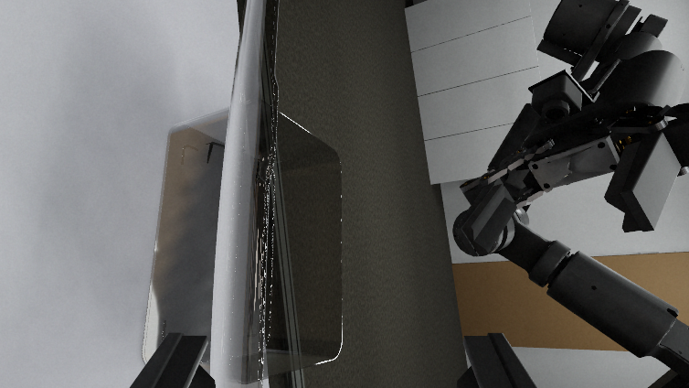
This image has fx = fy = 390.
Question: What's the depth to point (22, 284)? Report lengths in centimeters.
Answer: 25.3 cm

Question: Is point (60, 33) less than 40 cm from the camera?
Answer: yes

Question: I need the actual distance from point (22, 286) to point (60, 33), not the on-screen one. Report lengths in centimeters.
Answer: 18.5 cm

